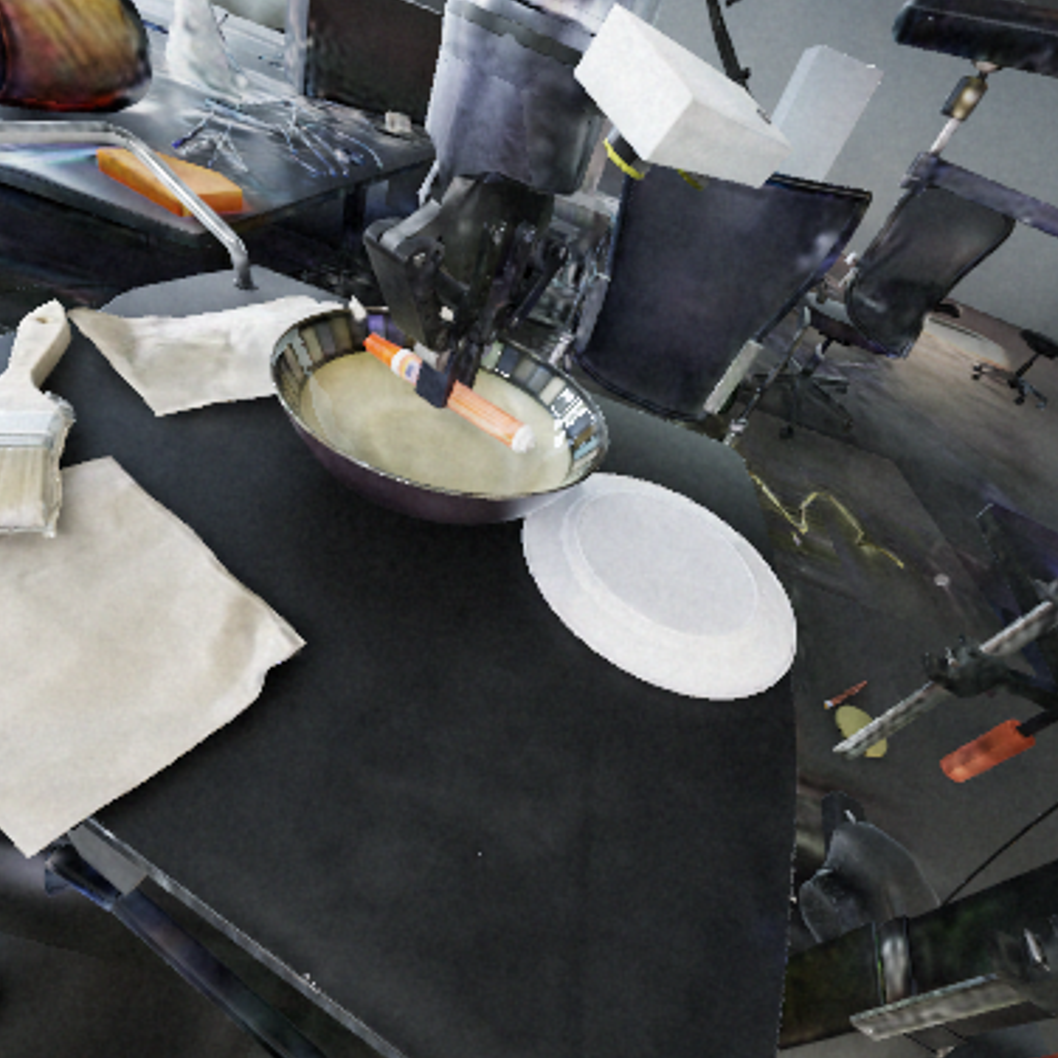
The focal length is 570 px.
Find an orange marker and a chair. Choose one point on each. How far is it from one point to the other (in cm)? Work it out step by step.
Orange marker: pixel (513, 437), depth ≈ 31.4 cm
Chair: pixel (682, 257), depth ≈ 119.1 cm
Offset across the image ≈ 61.0 cm
Depth offset = 119.1 - 31.4 = 87.7 cm
Distance = √(offset across the image² + depth offset²) = √(61.0² + 87.7²) = 106.8 cm
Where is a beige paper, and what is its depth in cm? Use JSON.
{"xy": [215, 350], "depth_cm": 39.2}
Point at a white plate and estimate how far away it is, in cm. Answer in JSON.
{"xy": [679, 634], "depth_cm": 31.7}
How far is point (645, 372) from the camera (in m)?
1.37
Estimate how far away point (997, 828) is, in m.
1.25
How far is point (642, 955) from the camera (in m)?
0.20
